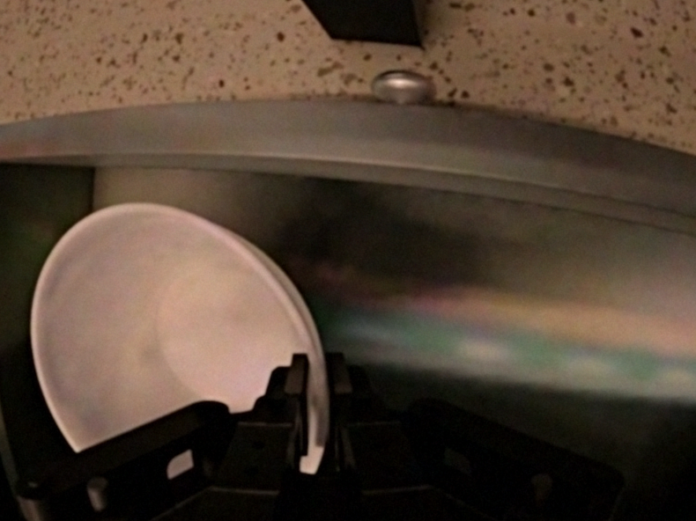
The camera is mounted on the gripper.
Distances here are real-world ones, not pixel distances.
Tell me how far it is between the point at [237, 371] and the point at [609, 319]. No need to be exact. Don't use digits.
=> Eight inches
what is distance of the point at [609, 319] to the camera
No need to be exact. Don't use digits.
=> Eight inches
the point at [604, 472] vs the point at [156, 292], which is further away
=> The point at [156, 292]
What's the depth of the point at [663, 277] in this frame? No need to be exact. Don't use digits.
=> Eight inches
